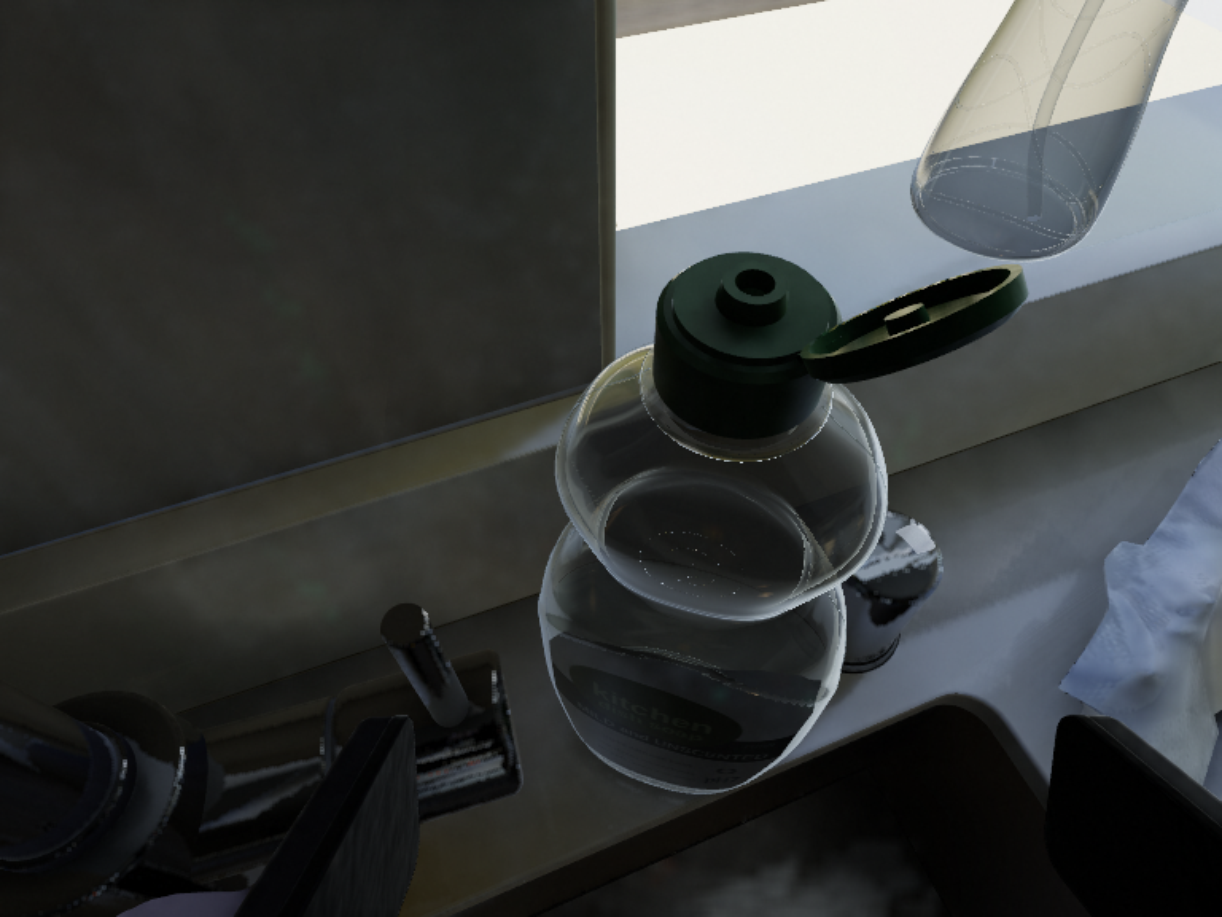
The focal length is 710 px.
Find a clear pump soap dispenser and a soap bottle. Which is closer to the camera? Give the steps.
Clear pump soap dispenser: pixel (1093, 69), depth ~ 23.7 cm
Soap bottle: pixel (662, 600), depth ~ 14.8 cm
Comparison: 14.8 < 23.7
Closer to the camera: soap bottle
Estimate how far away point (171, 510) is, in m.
0.227
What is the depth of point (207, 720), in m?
0.287
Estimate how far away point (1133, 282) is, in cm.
29.6
